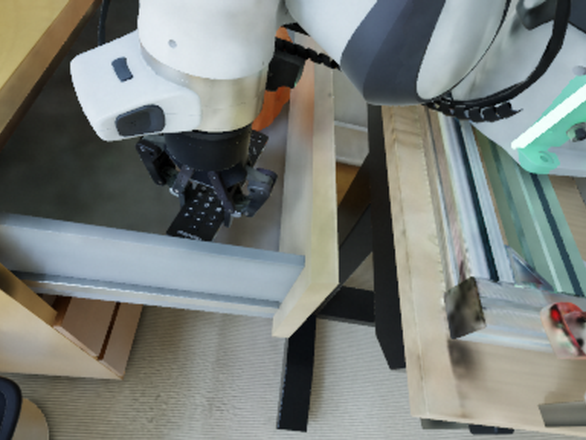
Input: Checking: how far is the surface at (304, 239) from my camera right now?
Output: 34.3cm
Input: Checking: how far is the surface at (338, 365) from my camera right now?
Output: 94.3cm
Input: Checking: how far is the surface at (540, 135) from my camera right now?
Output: 32.4cm
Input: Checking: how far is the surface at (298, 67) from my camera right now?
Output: 30.8cm
